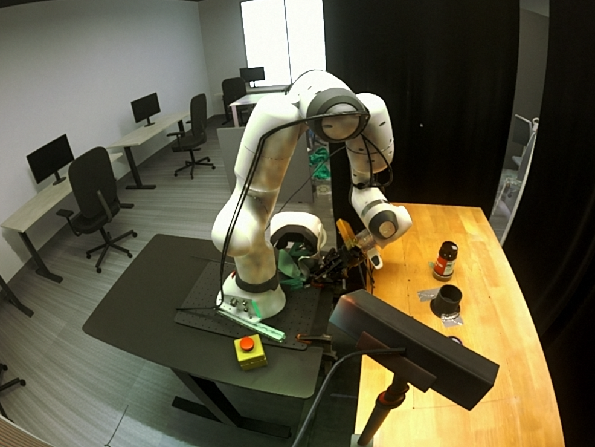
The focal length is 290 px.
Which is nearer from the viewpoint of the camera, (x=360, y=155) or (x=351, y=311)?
(x=351, y=311)

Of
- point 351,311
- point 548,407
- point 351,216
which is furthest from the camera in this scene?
point 351,216

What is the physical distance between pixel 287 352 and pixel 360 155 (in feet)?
1.881

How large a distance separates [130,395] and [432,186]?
2.145 metres

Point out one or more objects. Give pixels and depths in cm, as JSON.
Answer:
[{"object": "white vr headset", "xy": [281, 224], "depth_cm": 93.7}, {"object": "dark holder", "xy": [439, 306], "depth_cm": 79.9}]

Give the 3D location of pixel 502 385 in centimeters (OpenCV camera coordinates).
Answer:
(56.3, 44.7, 56.8)

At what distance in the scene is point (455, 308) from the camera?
781mm

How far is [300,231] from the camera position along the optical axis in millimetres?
909

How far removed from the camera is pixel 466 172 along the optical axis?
123.6 centimetres

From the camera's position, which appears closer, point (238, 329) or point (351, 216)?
point (238, 329)

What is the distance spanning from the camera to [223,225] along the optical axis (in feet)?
1.955

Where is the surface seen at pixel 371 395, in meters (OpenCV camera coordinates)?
(0.186, 0.438, 0.633)

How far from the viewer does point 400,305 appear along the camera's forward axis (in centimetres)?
86.3

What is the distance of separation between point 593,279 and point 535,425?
0.645 metres

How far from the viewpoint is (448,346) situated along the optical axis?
231mm

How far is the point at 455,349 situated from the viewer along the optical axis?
0.228 m

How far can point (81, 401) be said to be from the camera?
1.288 meters

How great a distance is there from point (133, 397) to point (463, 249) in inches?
78.42
